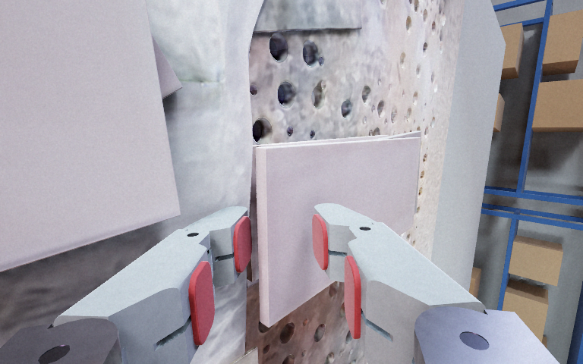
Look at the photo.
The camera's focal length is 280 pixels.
Operator: Give me the depth of point (x=230, y=33). I need it in centimetres. A rough figure will do. Spell it out.
Robot: Nineteen centimetres.
Operator: Say the depth of point (x=402, y=181). I need it in centimetres. A rough figure will do. Spell it out.
Robot: Thirty-four centimetres.
Operator: Tell me the distance from the viewpoint to point (x=187, y=299). I need it in centimetres. A rough figure will do. Spell it out.
Robot: Ten centimetres.
